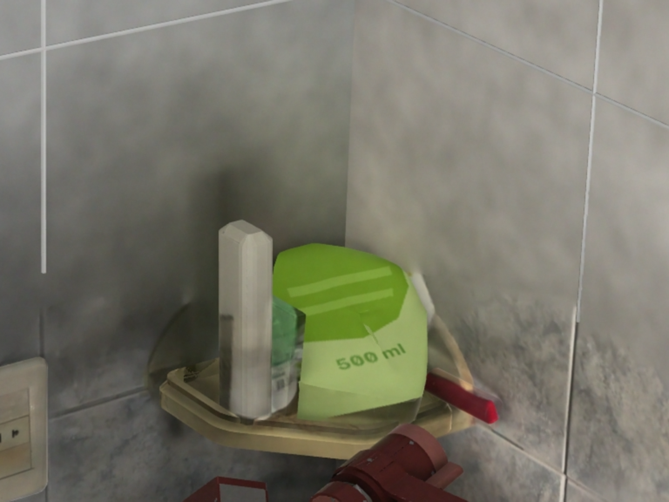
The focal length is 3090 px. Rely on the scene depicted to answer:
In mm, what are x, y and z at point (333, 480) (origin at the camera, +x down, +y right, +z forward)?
(165, -1, 2218)

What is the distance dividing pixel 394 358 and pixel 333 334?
0.172ft

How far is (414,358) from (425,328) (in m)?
0.033

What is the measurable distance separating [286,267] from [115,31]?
10.73 inches

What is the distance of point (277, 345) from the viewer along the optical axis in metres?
2.436

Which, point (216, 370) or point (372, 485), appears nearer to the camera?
point (372, 485)

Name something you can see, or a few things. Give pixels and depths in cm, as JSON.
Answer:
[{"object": "beige corner shelf", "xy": [179, 394], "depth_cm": 248.9}, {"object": "off-white container", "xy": [241, 331], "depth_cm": 240.0}, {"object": "red handle", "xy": [466, 393], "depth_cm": 245.3}]

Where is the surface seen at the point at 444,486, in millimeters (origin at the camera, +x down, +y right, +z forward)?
(170, 79, 2224)

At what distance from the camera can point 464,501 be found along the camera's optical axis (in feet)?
7.153

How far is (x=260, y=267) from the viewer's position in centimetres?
237.4

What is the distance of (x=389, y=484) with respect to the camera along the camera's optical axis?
2.198m

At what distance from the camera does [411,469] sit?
7.275ft

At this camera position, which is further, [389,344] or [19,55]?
[389,344]

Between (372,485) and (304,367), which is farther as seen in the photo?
(304,367)

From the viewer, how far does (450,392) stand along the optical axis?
2.461m

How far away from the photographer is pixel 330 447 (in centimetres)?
242.8

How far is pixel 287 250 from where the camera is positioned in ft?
8.366

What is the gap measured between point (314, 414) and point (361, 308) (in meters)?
0.099
